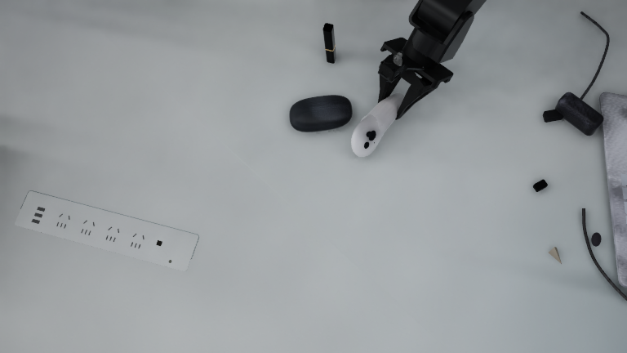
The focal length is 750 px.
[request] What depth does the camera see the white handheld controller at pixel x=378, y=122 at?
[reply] 112.6 cm
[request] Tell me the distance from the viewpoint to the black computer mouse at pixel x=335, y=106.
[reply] 118.7 cm
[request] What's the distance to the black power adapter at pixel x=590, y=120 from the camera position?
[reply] 112.9 cm
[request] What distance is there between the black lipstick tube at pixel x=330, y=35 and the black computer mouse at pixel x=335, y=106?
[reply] 11.1 cm
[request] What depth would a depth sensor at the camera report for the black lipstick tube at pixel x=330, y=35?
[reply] 116.3 cm
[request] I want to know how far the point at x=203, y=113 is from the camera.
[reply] 122.9 cm
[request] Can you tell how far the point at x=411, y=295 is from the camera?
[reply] 109.2 cm
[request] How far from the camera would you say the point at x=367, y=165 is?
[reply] 117.3 cm
